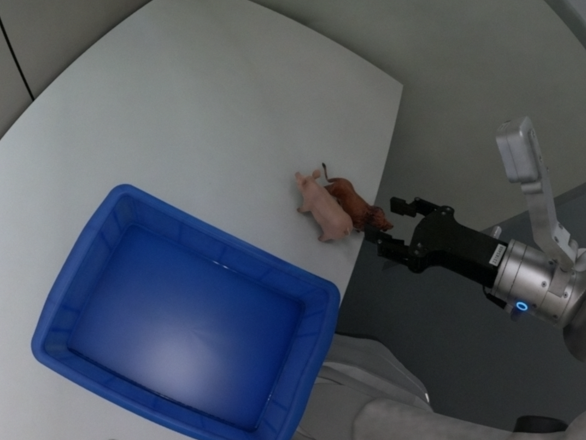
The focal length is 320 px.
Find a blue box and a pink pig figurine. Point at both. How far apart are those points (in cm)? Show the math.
Blue box: at (157, 300), depth ≈ 32.8 cm
Pink pig figurine: at (320, 198), depth ≈ 35.4 cm
Offset in the image plane ≈ 20.9 cm
Depth offset = 35.4 - 32.8 = 2.6 cm
Straight-line distance = sqrt(offset in the image plane^2 + depth offset^2) = sqrt(20.9^2 + 2.6^2) = 21.1 cm
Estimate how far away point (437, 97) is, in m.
0.512
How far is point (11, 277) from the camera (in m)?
0.298
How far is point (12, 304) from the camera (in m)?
0.291
